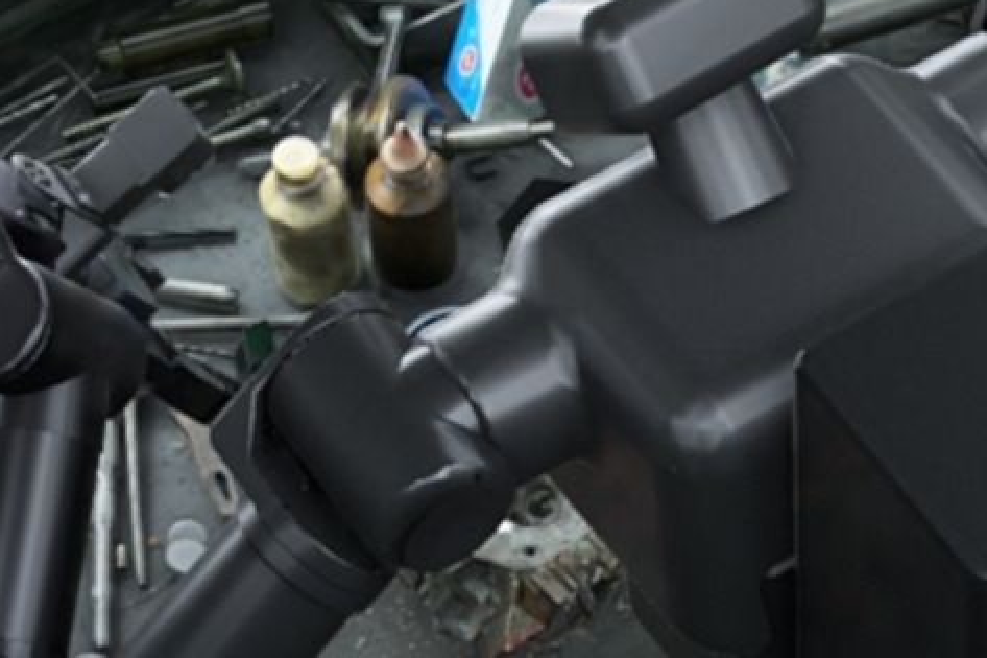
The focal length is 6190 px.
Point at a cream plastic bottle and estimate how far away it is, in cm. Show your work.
Pixel: (326, 245)
Opposite edges: (269, 240), (352, 222)
Size in the image = √((352 - 269)² + (240 - 222)²) = 85 px
Real size ≈ 5.5 cm
Distance from the camera = focal length × real size / size in the image = 6190 × 5.5 / 85 = 400.5 cm
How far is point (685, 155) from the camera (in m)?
3.35
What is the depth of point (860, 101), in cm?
340.5
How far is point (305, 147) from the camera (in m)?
3.96
